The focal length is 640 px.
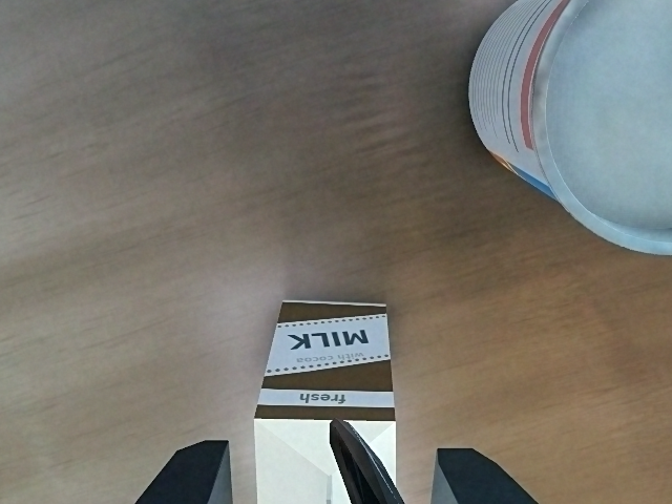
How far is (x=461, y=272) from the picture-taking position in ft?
0.746

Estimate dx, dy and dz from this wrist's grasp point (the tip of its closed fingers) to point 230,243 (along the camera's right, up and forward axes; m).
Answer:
(-0.036, 0.059, 0.066)

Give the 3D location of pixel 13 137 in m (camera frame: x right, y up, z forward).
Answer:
(-0.109, 0.039, 0.218)

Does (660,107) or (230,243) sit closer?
(660,107)

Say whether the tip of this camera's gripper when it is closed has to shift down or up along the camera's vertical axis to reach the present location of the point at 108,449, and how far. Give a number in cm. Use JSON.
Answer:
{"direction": "down", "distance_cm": 2.1}

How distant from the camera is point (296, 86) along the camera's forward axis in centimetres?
21.1

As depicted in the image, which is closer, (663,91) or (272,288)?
(663,91)

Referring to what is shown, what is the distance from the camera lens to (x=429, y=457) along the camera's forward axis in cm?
24.8

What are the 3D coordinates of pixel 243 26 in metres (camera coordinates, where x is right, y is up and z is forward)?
(-0.030, 0.072, 0.207)

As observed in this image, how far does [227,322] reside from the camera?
9.23 inches

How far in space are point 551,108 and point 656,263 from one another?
0.110m

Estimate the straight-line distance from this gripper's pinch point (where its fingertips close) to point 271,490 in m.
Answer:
0.015

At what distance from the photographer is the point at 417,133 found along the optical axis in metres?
0.215

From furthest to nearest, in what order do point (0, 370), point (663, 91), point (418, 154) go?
point (0, 370)
point (418, 154)
point (663, 91)

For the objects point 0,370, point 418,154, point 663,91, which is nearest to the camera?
point 663,91

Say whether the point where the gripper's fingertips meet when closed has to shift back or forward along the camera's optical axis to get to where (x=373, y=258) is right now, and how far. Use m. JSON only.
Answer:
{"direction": "forward", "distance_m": 0.067}

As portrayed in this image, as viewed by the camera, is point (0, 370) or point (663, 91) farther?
point (0, 370)

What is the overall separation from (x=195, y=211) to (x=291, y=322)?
0.170 ft

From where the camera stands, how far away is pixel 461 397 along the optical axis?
24.1cm

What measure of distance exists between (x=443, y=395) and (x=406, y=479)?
0.039m

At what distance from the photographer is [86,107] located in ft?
0.704

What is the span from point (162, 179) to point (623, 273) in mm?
164

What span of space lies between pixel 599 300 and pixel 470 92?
88 mm

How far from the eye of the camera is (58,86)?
213mm

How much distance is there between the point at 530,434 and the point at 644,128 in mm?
139

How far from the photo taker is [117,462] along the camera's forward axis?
9.89 inches

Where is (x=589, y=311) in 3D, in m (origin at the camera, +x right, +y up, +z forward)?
(0.091, -0.021, 0.230)
